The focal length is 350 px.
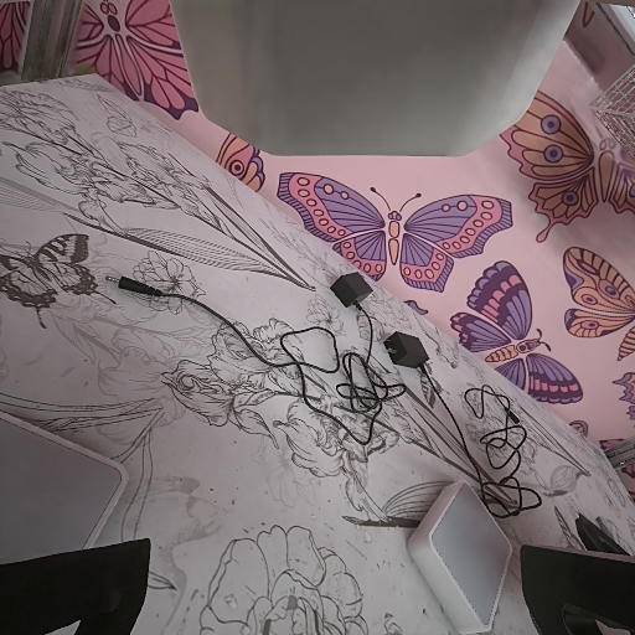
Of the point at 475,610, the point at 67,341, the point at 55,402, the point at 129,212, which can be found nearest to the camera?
the point at 55,402

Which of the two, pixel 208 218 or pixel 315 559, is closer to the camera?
pixel 315 559

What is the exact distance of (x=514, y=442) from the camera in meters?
0.507

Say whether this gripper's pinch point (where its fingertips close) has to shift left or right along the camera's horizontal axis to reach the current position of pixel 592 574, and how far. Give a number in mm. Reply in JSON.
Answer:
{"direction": "right", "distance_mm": 46}

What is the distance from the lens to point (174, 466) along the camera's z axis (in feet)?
0.659

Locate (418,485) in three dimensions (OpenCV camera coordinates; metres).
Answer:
(0.092, 0.152, 0.320)

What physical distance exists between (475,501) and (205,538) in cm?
24.6

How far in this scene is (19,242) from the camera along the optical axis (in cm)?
22.7

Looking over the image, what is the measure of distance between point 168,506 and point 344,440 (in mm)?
150

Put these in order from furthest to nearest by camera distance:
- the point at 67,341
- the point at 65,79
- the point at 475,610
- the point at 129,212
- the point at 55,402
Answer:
1. the point at 65,79
2. the point at 129,212
3. the point at 475,610
4. the point at 67,341
5. the point at 55,402

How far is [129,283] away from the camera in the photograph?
250 mm

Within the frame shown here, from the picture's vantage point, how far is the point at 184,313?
27.5cm

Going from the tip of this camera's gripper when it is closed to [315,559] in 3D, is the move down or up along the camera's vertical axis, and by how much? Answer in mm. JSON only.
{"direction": "down", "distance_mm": 88}

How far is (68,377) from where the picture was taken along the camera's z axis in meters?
0.196

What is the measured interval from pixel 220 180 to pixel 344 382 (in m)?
0.299

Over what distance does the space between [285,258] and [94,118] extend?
0.793ft

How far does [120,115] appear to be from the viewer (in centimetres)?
39.9

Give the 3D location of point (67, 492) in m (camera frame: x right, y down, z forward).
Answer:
(-0.104, 0.073, 0.147)

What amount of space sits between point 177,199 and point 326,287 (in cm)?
19.5

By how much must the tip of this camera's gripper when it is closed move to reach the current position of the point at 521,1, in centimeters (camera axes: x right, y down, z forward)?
(0.8, -8.2, -6.3)

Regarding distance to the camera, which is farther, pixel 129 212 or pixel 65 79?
pixel 65 79

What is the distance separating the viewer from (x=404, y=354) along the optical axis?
0.419 metres

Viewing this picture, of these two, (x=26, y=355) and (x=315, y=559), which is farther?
(x=315, y=559)

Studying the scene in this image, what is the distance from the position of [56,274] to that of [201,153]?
30.3cm

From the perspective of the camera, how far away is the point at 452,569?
251 mm

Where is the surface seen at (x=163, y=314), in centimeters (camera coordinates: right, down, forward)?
(-11.4, -0.2, 26.2)

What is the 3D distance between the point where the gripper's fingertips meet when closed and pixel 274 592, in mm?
142
